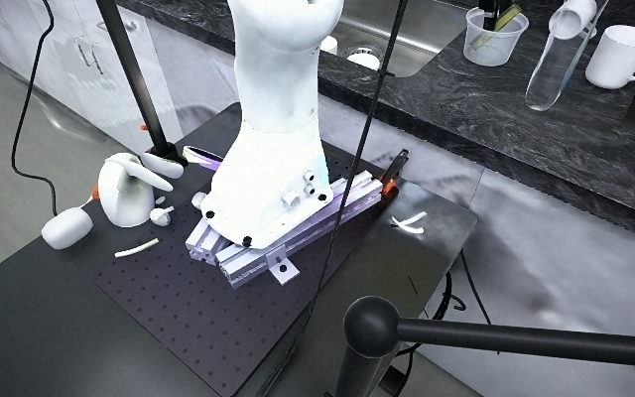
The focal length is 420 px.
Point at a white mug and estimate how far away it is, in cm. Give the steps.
Pixel: (615, 45)
Edge pixels: (610, 27), (610, 89)
Apparent size = 89 - 27 = 62 px
Actual size ≈ 11.1 cm
Distance from the camera = focal length × actual size / apparent size = 420 × 11.1 / 62 = 75.2 cm
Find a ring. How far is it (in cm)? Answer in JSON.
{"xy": [209, 160], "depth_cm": 69.4}
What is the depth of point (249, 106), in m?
0.549
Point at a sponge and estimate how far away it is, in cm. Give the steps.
Pixel: (502, 19)
Edge pixels: (496, 25), (518, 5)
Apparent size = √((518 - 496)² + (25 - 5)²) = 30 px
Actual size ≈ 5.9 cm
Distance from the camera = focal length × actual size / apparent size = 420 × 5.9 / 30 = 82.6 cm
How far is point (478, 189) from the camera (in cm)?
76.2
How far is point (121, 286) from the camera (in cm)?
63.9
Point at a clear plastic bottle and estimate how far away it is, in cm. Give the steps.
Pixel: (567, 55)
Edge pixels: (546, 42), (579, 59)
Apparent size = √((579 - 546)² + (59 - 42)²) = 37 px
Actual size ≈ 5.8 cm
Distance from the camera = focal length × actual size / apparent size = 420 × 5.8 / 37 = 65.8 cm
